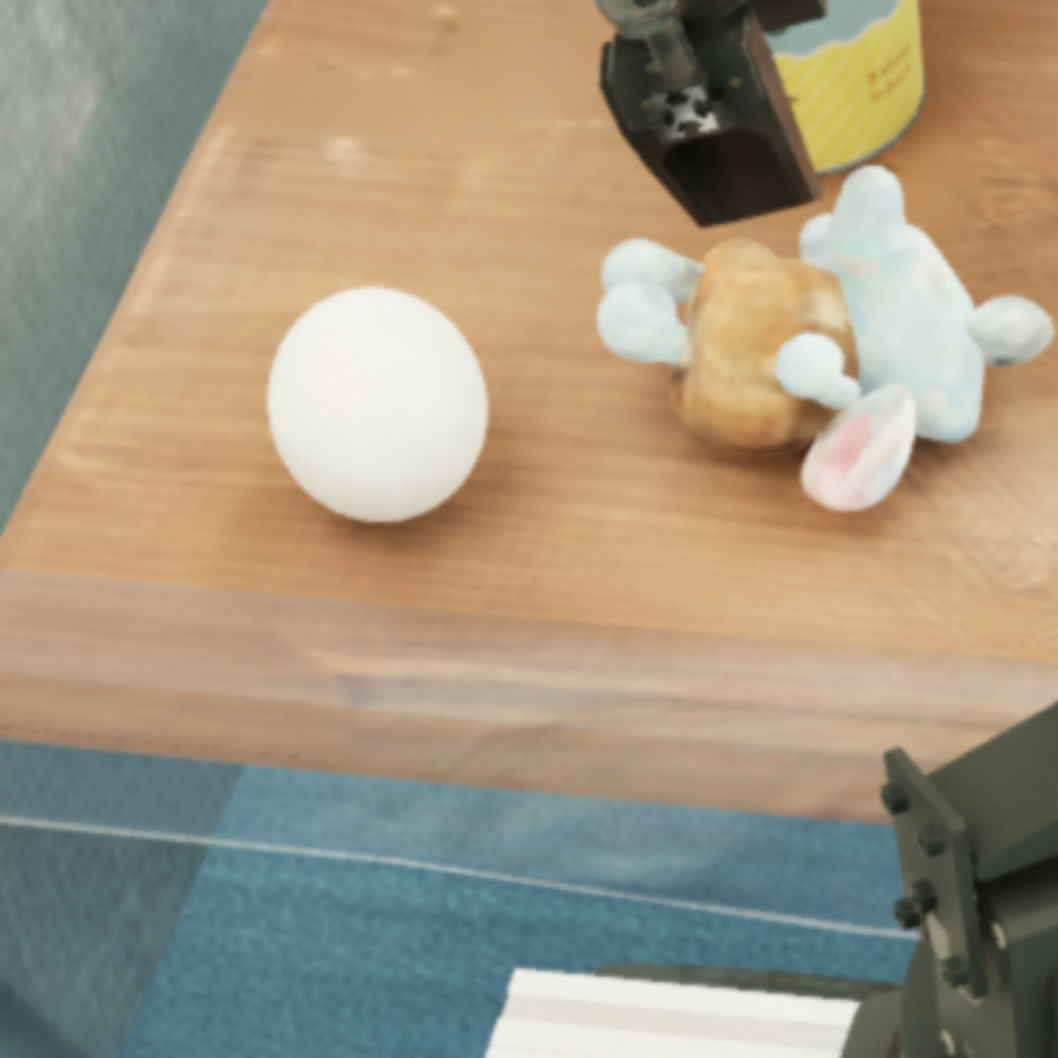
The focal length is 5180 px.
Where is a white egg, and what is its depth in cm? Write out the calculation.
Pixel: (371, 422)
Opposite edges: (295, 323), (459, 487)
Size in pixels = sqrt((459 - 295)^2 + (487 - 323)^2) = 232 px
Physical size: about 4.6 cm
Distance = focal length * physical size / size in pixels = 5180 * 4.6 / 232 = 102.7 cm
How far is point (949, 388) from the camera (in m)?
1.015
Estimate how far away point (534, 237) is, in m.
1.089
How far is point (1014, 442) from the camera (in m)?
1.025
